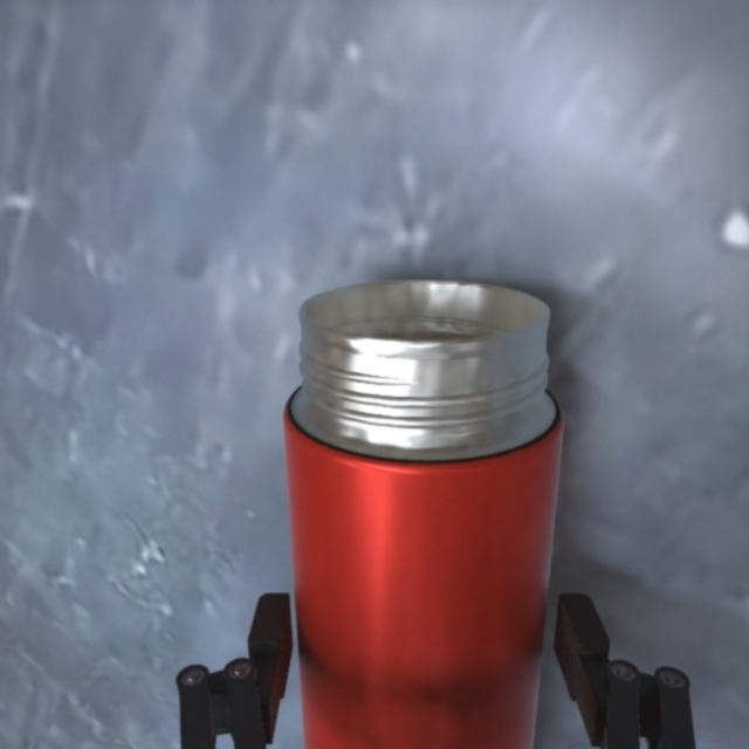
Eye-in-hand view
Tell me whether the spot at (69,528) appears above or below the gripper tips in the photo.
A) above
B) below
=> A
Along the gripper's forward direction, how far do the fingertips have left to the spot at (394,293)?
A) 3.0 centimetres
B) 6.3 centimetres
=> A
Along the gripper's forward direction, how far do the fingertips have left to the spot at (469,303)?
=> 2.7 centimetres
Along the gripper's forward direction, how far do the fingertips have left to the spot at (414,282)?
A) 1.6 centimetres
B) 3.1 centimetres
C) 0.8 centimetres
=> B
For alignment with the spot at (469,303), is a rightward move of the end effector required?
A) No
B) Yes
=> B
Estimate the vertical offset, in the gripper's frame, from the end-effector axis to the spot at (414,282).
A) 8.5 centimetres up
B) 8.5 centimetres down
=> A
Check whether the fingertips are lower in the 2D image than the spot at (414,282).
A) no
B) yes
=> B
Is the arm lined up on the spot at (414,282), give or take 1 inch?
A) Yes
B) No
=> B
